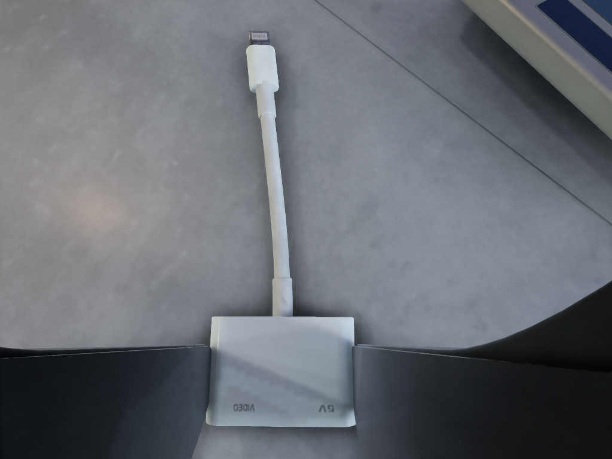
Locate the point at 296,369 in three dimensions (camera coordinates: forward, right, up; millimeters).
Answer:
(94, -2, -35)

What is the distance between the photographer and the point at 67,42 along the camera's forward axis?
0.435ft

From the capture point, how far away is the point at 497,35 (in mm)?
126

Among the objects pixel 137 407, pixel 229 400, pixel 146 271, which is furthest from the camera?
pixel 146 271

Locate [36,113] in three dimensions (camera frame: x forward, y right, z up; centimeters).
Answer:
(12.7, -9.1, 3.9)

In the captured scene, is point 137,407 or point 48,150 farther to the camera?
point 48,150

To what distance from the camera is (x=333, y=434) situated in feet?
0.329

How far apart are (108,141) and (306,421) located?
0.104 metres

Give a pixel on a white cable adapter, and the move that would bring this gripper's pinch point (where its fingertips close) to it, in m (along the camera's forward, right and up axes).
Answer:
(254, 366), offset (-0.004, -0.006, 0.000)

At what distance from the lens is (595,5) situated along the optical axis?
101 millimetres

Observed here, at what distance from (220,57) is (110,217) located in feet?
0.212

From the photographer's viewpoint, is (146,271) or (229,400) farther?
(146,271)

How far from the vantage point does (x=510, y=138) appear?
11.7 centimetres

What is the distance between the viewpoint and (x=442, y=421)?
0.038 meters

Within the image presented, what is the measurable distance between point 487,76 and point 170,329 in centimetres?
12.7

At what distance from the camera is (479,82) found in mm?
122

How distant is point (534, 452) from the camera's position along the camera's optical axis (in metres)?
0.024

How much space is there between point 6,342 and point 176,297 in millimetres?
51
